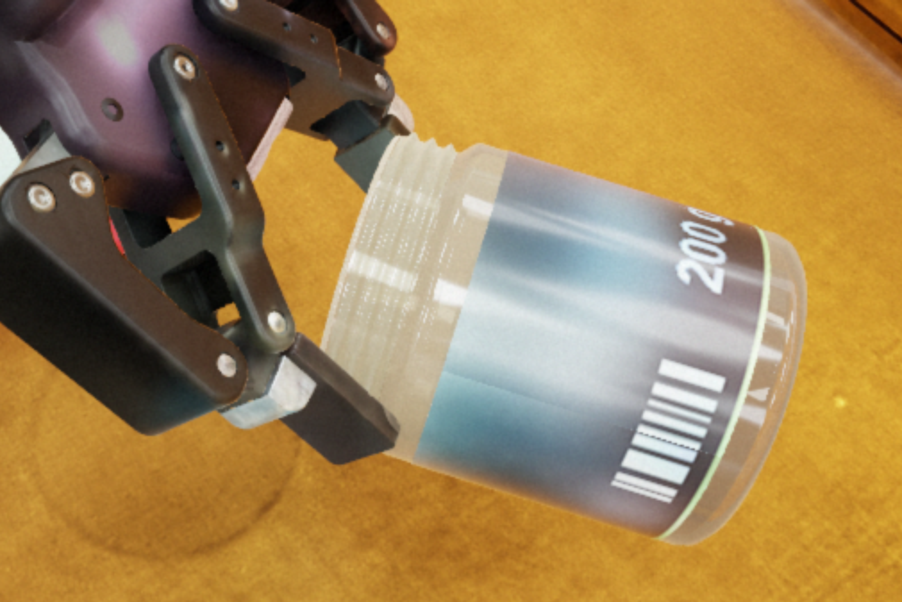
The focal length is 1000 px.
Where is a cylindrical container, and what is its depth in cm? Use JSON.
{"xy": [488, 342], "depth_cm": 22.4}
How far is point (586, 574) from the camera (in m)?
0.323
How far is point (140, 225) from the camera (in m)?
0.229
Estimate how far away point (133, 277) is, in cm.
19.1
